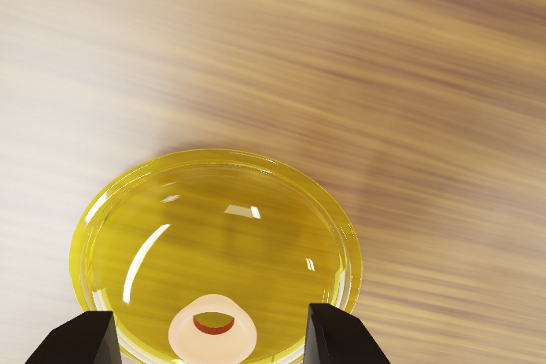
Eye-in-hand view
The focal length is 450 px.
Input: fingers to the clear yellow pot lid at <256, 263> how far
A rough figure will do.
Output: 0.02 m
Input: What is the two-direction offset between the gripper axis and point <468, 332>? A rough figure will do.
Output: right: 0.09 m and down: 0.03 m
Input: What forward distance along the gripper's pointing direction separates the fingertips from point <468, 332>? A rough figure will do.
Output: 0.03 m
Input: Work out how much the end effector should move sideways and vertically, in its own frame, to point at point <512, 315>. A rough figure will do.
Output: right: 0.10 m and down: 0.02 m
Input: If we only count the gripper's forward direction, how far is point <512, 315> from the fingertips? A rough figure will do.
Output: 0.03 m
